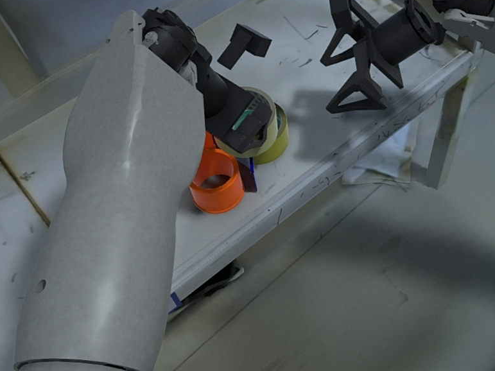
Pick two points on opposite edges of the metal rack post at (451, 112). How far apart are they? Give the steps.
Real size ≈ 5.0 cm
Edges: (441, 110), (465, 116)
Apparent size = √((465 − 441)² + (116 − 110)²) = 25 px
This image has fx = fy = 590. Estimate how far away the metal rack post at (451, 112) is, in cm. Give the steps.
Distance = focal length × real size ÷ apparent size = 590 × 5.0 ÷ 25 = 118.0 cm
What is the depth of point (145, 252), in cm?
44.7
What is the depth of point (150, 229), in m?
0.46
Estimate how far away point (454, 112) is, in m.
1.16
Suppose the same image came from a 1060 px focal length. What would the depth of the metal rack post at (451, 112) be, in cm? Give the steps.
Distance = focal length × real size ÷ apparent size = 1060 × 5.0 ÷ 25 = 212.0 cm
